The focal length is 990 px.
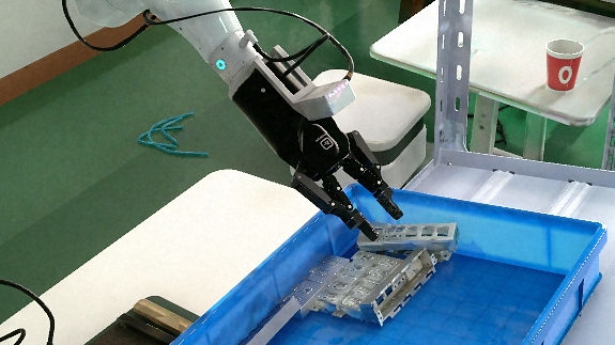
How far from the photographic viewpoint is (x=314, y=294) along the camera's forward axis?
1.18 m

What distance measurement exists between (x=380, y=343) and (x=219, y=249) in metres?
0.77

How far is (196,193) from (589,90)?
3.437ft

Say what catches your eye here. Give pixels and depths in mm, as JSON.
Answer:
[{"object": "silver metal bracket", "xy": [267, 326], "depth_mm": 1114}, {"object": "paper cup", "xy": [570, 57], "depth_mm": 2366}]

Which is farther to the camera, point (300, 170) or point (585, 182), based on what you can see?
point (585, 182)

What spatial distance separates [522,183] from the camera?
138.8 centimetres

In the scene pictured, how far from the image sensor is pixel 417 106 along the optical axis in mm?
3138

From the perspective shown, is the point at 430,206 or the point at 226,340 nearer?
the point at 226,340

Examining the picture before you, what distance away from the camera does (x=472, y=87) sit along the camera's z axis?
2.47 metres

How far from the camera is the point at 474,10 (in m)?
2.89

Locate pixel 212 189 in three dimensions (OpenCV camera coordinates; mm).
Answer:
(-193, 35, 2012)

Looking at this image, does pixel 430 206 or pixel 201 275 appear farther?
pixel 201 275

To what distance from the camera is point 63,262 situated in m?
2.92

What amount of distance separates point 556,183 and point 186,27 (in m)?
0.56

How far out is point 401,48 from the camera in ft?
8.78

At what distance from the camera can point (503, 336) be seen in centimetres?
107.8

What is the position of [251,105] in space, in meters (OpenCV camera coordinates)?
(-0.067, -0.081, 1.191)

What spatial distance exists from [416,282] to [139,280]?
2.363ft
